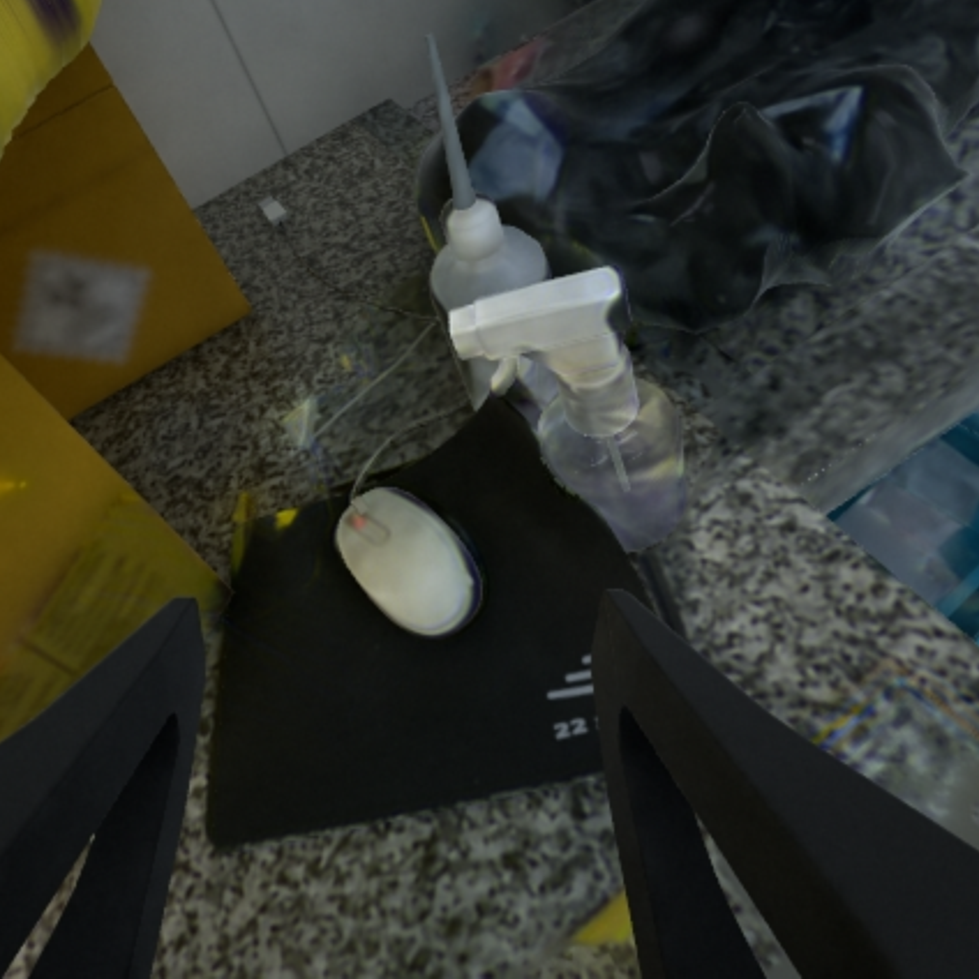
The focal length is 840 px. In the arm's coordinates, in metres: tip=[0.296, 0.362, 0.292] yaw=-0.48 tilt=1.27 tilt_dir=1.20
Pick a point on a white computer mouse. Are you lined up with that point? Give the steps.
White computer mouse: at (437, 589)
Spot straight below the gripper: (620, 944)
Error right in the picture ≈ -0.057 m
Error up in the picture ≈ 0.136 m
Picture right, in the arm's axes = (cos(yaw), sin(yaw)) = (cos(-0.48), sin(-0.48)) = (0.887, -0.462)
Picture up, in the arm's axes = (-sin(yaw), cos(yaw)) = (0.462, 0.887)
Move = error right × picture right + error up × picture up = -0.057 × (0.887, -0.462) + 0.136 × (0.462, 0.887) = (0.012, 0.147) m
New position = tip + move = (0.296, 0.362) + (0.012, 0.147) = (0.308, 0.509) m
Length of the move = √(0.012² + 0.147²) = 0.147 m
Lined up (within 0.02 m)? 0.147 ≥ 0.02, so no
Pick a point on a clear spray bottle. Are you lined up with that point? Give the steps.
Clear spray bottle: at (643, 492)
Spot straight below the gripper: (620, 944)
Error right in the picture ≈ 0.040 m
Error up in the picture ≈ 0.154 m
Picture right, in the arm's axes = (cos(yaw), sin(yaw)) = (cos(-0.48), sin(-0.48)) = (0.887, -0.462)
Picture up, in the arm's axes = (-sin(yaw), cos(yaw)) = (0.462, 0.887)
Move = error right × picture right + error up × picture up = 0.040 × (0.887, -0.462) + 0.154 × (0.462, 0.887) = (0.107, 0.118) m
New position = tip + move = (0.296, 0.362) + (0.107, 0.118) = (0.403, 0.480) m
Length of the move = √(0.107² + 0.118²) = 0.159 m
Lined up (within 0.02 m)? 0.159 ≥ 0.02, so no
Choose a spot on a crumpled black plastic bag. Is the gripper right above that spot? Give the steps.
Crumpled black plastic bag: at (668, 151)
Spot straight below the gripper: (620, 944)
Error right in the picture ≈ 0.091 m
Error up in the picture ≈ 0.361 m
Picture right, in the arm's axes = (cos(yaw), sin(yaw)) = (cos(-0.48), sin(-0.48)) = (0.887, -0.462)
Picture up, in the arm's axes = (-sin(yaw), cos(yaw)) = (0.462, 0.887)
Move = error right × picture right + error up × picture up = 0.091 × (0.887, -0.462) + 0.361 × (0.462, 0.887) = (0.247, 0.278) m
New position = tip + move = (0.296, 0.362) + (0.247, 0.278) = (0.543, 0.640) m
Length of the move = √(0.247² + 0.278²) = 0.372 m
Lined up (within 0.02 m)? 0.372 ≥ 0.02, so no
